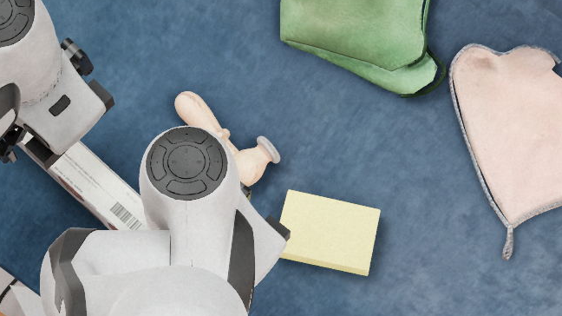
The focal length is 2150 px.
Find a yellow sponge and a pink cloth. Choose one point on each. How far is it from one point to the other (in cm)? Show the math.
Yellow sponge: at (331, 227), depth ≈ 221.2 cm
Pink cloth: at (503, 112), depth ≈ 224.6 cm
Offset in the image plane ≈ 21.6 cm
Depth offset = 224.6 - 221.2 = 3.4 cm
Distance = √(offset in the image plane² + depth offset²) = √(21.6² + 3.4²) = 21.9 cm
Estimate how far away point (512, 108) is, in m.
2.25
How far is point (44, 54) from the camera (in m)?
1.88
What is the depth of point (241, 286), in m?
1.84
